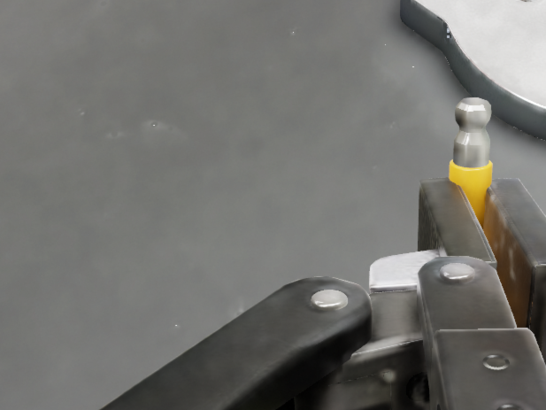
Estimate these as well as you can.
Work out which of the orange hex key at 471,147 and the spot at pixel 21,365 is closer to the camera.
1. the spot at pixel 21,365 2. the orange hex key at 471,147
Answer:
2. the orange hex key at 471,147
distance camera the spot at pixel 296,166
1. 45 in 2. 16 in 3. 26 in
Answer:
2. 16 in
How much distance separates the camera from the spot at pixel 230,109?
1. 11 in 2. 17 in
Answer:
2. 17 in
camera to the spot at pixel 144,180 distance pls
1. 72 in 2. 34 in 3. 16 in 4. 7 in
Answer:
3. 16 in
